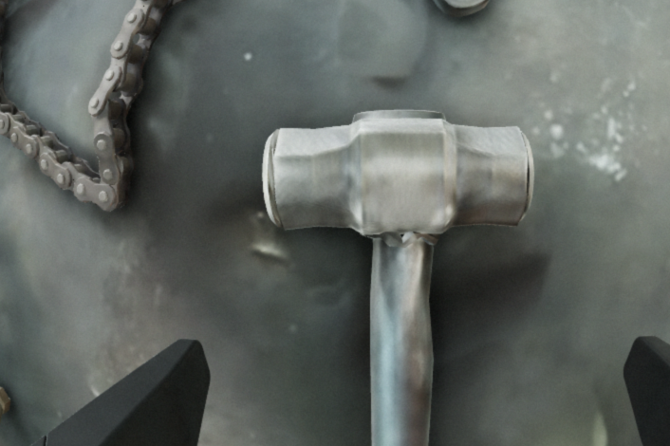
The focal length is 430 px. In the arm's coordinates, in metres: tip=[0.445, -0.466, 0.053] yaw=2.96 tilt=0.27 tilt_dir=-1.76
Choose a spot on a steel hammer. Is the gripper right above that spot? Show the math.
Steel hammer: at (415, 154)
Spot straight below the gripper: (406, 277)
Gap right in the image ~ 0.003 m
Gap up in the image ~ 0.040 m
Image right, in the arm's axes = (cos(yaw), sin(yaw)) = (cos(2.96), sin(2.96)) = (-0.984, 0.181)
Image up, in the arm's axes = (-sin(yaw), cos(yaw)) = (-0.181, -0.984)
Move = gap right * image right + gap up * image up = 0.003 * (-0.984, 0.181) + 0.040 * (-0.181, -0.984) = (-0.010, -0.039) m
Target = tip + move = (0.445, -0.466) + (-0.010, -0.039) = (0.435, -0.505) m
Distance to move = sqrt((-0.010)**2 + (-0.039)**2) = 0.040 m
Lined up (within 0.02 m)? 0.040 >= 0.02, so no
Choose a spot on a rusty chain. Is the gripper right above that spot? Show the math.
Rusty chain: at (123, 80)
Spot straight below the gripper: (406, 277)
Gap right in the image ~ -0.111 m
Gap up in the image ~ 0.078 m
Image right, in the arm's axes = (cos(yaw), sin(yaw)) = (cos(2.96), sin(2.96)) = (-0.984, 0.181)
Image up, in the arm's axes = (-sin(yaw), cos(yaw)) = (-0.181, -0.984)
Move = gap right * image right + gap up * image up = -0.111 * (-0.984, 0.181) + 0.078 * (-0.181, -0.984) = (0.095, -0.097) m
Target = tip + move = (0.445, -0.466) + (0.095, -0.097) = (0.540, -0.563) m
Distance to move = sqrt(0.095**2 + (-0.097)**2) = 0.136 m
Lined up (within 0.02 m)? 0.136 >= 0.02, so no
